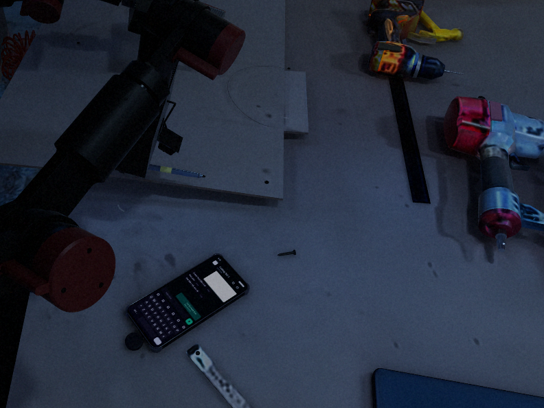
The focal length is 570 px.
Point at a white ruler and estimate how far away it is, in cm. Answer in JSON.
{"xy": [215, 374], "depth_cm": 71.4}
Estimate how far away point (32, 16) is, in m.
0.90
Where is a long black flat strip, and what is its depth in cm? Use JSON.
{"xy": [405, 135], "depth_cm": 104.7}
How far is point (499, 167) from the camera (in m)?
0.92
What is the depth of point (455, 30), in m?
1.27
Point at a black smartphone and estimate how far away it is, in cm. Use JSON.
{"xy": [219, 290], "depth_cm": 78.9}
